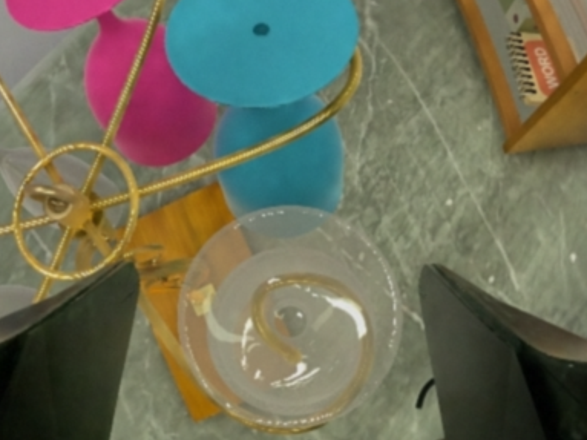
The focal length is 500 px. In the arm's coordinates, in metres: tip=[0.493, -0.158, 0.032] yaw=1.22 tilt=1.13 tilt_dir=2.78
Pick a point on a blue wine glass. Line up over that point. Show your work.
Blue wine glass: pixel (287, 17)
Going straight down, the gripper lands at: (280, 263)
Gap right in the image ~ 0.002 m
Gap up in the image ~ 0.097 m
Image right, in the arm's axes = (cos(yaw), sin(yaw)) = (cos(1.22), sin(1.22)) = (0.344, 0.939)
Image up, in the arm's axes = (-sin(yaw), cos(yaw)) = (-0.939, 0.344)
Move = gap right * image right + gap up * image up = 0.002 * (0.344, 0.939) + 0.097 * (-0.939, 0.344) = (-0.090, 0.035) m
New position = tip + move = (0.493, -0.158) + (-0.090, 0.035) = (0.403, -0.123) m
Length of the move = sqrt((-0.090)**2 + 0.035**2) = 0.097 m
Already lined up (within 0.02 m)? 0.097 >= 0.02, so no
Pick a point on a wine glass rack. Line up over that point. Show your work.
Wine glass rack: pixel (160, 230)
Going straight down, the gripper lands at: (280, 263)
Gap right in the image ~ -0.134 m
Gap up in the image ~ 0.082 m
Image right, in the arm's axes = (cos(yaw), sin(yaw)) = (cos(1.22), sin(1.22)) = (0.344, 0.939)
Image up, in the arm's axes = (-sin(yaw), cos(yaw)) = (-0.939, 0.344)
Move = gap right * image right + gap up * image up = -0.134 * (0.344, 0.939) + 0.082 * (-0.939, 0.344) = (-0.123, -0.098) m
New position = tip + move = (0.493, -0.158) + (-0.123, -0.098) = (0.370, -0.256) m
Length of the move = sqrt((-0.123)**2 + (-0.098)**2) = 0.157 m
Already lined up (within 0.02 m)? 0.157 >= 0.02, so no
